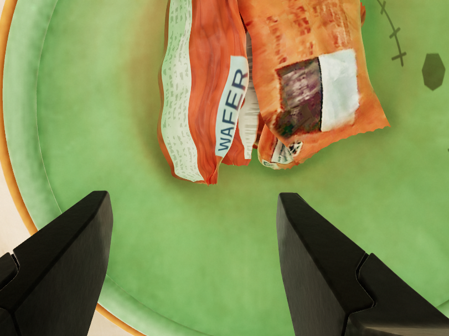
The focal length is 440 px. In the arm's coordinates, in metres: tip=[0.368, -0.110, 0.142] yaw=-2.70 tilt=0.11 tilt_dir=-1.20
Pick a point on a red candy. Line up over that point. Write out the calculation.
Red candy: pixel (197, 56)
Where the gripper would land: (196, 129)
Gap right in the image ≈ 0.001 m
Gap up in the image ≈ 0.028 m
Image right, in the arm's axes = (cos(yaw), sin(yaw)) = (cos(-2.70), sin(-2.70)) = (-0.904, -0.427)
Image up, in the arm's axes = (-sin(yaw), cos(yaw)) = (0.427, -0.904)
Move = gap right · image right + gap up · image up = 0.001 · (-0.904, -0.427) + 0.028 · (0.427, -0.904) = (0.011, -0.026) m
Goal = tip + move = (0.368, -0.110) + (0.011, -0.026) = (0.379, -0.136) m
Distance to move = √(0.011² + (-0.026)²) = 0.028 m
Lined up before the move (within 0.02 m)? 0.028 ≥ 0.02, so no
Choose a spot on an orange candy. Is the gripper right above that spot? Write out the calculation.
Orange candy: pixel (323, 43)
Where the gripper would land: (196, 129)
Gap right in the image ≈ 0.050 m
Gap up in the image ≈ 0.032 m
Image right, in the arm's axes = (cos(yaw), sin(yaw)) = (cos(-2.70), sin(-2.70)) = (-0.904, -0.427)
Image up, in the arm's axes = (-sin(yaw), cos(yaw)) = (0.427, -0.904)
Move = gap right · image right + gap up · image up = 0.050 · (-0.904, -0.427) + 0.032 · (0.427, -0.904) = (-0.032, -0.050) m
Goal = tip + move = (0.368, -0.110) + (-0.032, -0.050) = (0.336, -0.160) m
Distance to move = √((-0.032)² + (-0.050)²) = 0.059 m
Lined up (within 0.02 m)? 0.059 ≥ 0.02, so no
